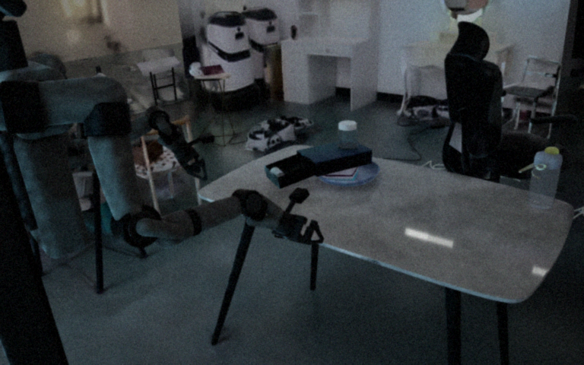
Need to know if pixel (150, 236) is further from the camera than the blue plate at (366, 177).
[a] No
[b] Yes
[a] No

What is the depth value of the black office chair at (468, 153)?
[a] 2.66 meters
[b] 4.39 meters
[a] 2.66 meters

Which is closer: the dark blue box at (311, 166), pixel (453, 325)?
[a] pixel (453, 325)
[b] the dark blue box at (311, 166)
[a] pixel (453, 325)

Say the depth of the clear water bottle at (541, 186).
[a] 7.36 meters
[b] 1.46 meters
[c] 2.51 meters
[d] 4.29 meters
[b] 1.46 meters

What depth does the camera see pixel (4, 310) at?
[a] 1.03 meters
[b] 0.59 meters
[a] 1.03 meters

From the dark blue box at (311, 166), how far is the clear water bottle at (541, 186)?
[a] 1.34 meters
[b] 0.75 meters
[b] 0.75 meters

Compute the norm of the vector from the black office chair at (468, 153) to the blue plate at (366, 177).
[a] 1.14 meters
[b] 2.10 meters
[a] 1.14 meters

does pixel (52, 226) sit further than 0.4 meters away from the lens
[a] No
[b] Yes
[b] Yes

